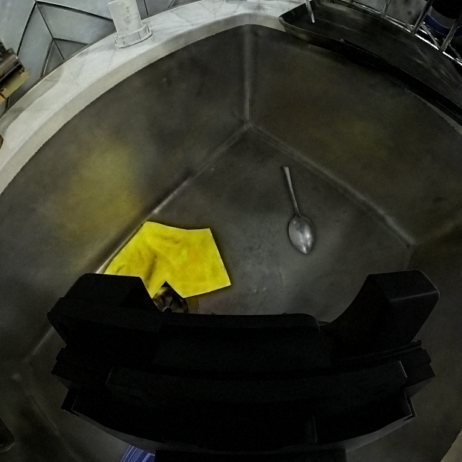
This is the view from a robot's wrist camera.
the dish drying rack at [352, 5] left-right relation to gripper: right
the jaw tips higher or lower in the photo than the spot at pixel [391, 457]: higher
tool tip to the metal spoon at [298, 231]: 0.205 metres
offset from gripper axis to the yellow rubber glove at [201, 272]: left 0.063 metres and down 0.076 metres
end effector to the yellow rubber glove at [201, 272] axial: 0.147 metres
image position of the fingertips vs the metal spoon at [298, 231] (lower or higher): lower
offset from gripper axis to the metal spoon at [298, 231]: right 0.078 metres and down 0.028 metres
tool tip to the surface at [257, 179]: 0.268 metres
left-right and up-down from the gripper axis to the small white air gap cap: left 0.129 metres and up 0.239 metres
